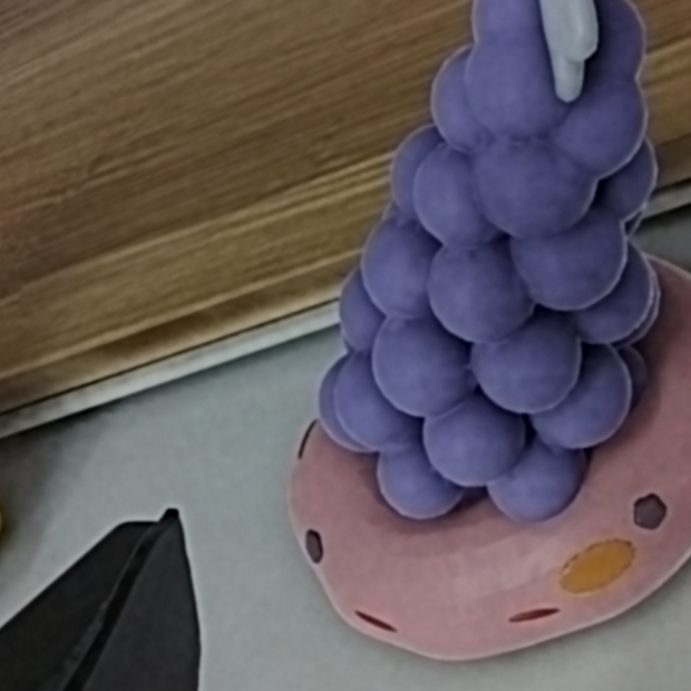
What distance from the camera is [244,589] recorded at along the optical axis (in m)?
0.200

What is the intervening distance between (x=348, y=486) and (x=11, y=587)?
0.088m

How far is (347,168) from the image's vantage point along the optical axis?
21.6 centimetres

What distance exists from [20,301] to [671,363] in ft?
0.467

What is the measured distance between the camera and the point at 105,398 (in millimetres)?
238

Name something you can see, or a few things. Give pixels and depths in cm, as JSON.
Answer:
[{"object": "white wire shelf", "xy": [98, 128], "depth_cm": 27.4}]

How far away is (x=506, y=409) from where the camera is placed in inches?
5.60

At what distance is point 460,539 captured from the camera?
0.504ft

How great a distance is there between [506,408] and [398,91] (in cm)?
9.7

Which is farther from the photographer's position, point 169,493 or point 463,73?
point 169,493

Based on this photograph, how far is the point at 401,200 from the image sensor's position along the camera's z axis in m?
0.138

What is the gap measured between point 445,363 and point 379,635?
0.151ft

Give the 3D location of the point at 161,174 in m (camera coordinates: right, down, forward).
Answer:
(-0.035, -0.033, 0.249)

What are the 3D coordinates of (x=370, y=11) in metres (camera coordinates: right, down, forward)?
(0.005, -0.063, 0.241)

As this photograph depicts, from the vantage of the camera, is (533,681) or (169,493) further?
(169,493)

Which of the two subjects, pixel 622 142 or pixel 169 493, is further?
pixel 169 493

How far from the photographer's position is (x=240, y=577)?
7.94 inches

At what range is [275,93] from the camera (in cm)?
24.3
